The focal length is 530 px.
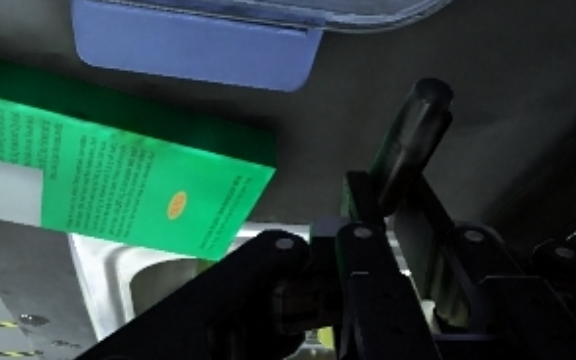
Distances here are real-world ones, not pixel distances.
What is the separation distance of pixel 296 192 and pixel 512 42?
12.3cm

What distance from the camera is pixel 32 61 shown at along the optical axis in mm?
198

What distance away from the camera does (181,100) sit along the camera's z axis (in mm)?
217

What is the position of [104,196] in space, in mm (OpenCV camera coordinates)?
(-81, 7, 231)

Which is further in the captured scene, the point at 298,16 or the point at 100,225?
the point at 100,225

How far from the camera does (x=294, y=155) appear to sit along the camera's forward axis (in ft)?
0.81

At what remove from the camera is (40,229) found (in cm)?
29.4

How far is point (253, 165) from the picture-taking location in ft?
0.71

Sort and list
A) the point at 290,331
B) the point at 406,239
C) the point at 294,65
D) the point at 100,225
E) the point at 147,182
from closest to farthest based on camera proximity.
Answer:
the point at 290,331, the point at 406,239, the point at 294,65, the point at 147,182, the point at 100,225

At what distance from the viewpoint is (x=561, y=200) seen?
225 millimetres

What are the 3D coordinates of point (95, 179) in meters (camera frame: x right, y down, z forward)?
(-0.082, -0.001, 0.221)

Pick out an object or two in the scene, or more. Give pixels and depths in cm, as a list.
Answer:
- green box (12, 110): 18.9 cm

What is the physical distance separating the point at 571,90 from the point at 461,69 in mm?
50

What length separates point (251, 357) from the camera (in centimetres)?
11.5

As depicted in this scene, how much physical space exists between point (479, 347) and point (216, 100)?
6.00 inches

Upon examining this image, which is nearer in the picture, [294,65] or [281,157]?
[294,65]

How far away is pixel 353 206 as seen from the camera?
0.14m

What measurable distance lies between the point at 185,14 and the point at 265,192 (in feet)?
0.41
